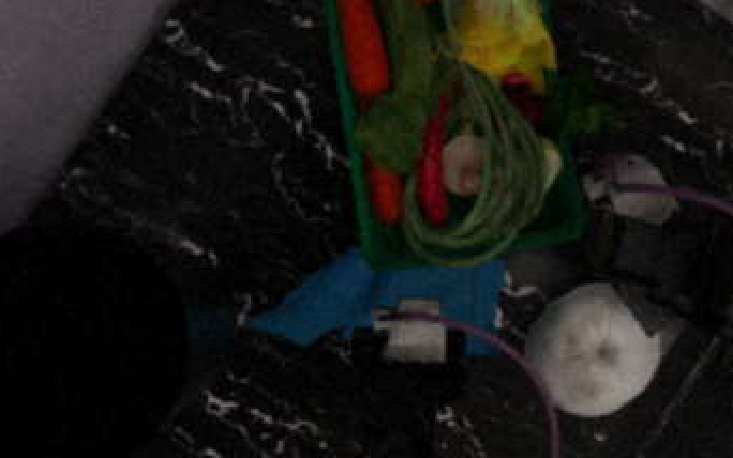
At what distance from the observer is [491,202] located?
110.1cm

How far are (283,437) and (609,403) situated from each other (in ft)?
1.271

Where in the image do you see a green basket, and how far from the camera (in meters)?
(369, 230), 1.146 meters

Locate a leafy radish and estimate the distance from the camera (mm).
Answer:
[579,88], 1105 mm

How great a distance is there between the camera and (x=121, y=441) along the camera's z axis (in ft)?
3.474

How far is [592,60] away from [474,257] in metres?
0.281

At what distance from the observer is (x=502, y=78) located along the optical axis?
3.832 feet

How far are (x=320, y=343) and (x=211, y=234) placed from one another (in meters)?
0.181

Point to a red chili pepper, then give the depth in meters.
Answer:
(429,163), 1.129 meters

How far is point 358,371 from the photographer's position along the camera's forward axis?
104.2 centimetres

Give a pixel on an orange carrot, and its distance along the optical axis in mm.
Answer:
(365, 80), 1130 mm

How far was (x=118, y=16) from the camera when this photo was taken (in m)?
1.190

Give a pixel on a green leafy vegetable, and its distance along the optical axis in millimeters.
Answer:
[419,75], 1136 millimeters

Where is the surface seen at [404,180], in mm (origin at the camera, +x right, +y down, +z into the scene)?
(44, -56, 1205)

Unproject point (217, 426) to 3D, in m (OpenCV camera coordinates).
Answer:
(-0.172, 0.231, 1.227)

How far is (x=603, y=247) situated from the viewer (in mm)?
860

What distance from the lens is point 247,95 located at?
4.039 feet

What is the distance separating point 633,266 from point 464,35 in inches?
15.14

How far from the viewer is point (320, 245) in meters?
1.218

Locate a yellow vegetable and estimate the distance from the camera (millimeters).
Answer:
(496, 26), 1088 millimeters
